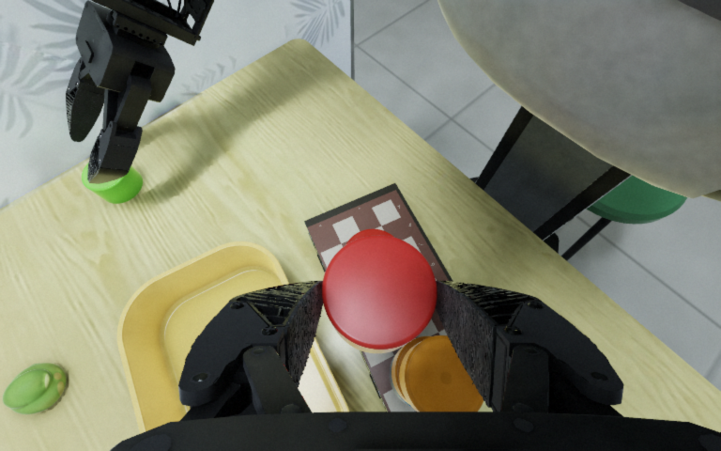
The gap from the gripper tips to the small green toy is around 379 mm.
